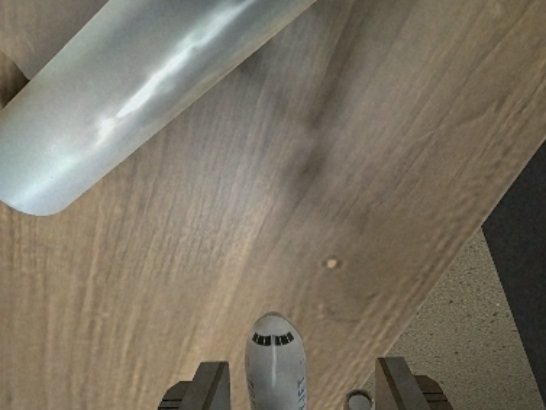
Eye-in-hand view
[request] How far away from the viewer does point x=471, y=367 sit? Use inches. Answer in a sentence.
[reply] In this image, the depth of point x=471, y=367 is roughly 72 inches.
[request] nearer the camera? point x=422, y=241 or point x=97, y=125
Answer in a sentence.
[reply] The nearer to the camera, of point x=422, y=241 and point x=97, y=125, is point x=97, y=125.
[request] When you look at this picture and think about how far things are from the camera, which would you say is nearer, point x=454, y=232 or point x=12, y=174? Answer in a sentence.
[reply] Of point x=454, y=232 and point x=12, y=174, the lower depth value goes to point x=12, y=174.
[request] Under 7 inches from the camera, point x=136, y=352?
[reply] nope
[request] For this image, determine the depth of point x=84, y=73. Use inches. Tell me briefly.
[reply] The scene depth at point x=84, y=73 is 8 inches.
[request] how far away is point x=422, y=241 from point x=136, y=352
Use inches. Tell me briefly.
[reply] Going straight from point x=136, y=352 to point x=422, y=241 covers 7 inches.
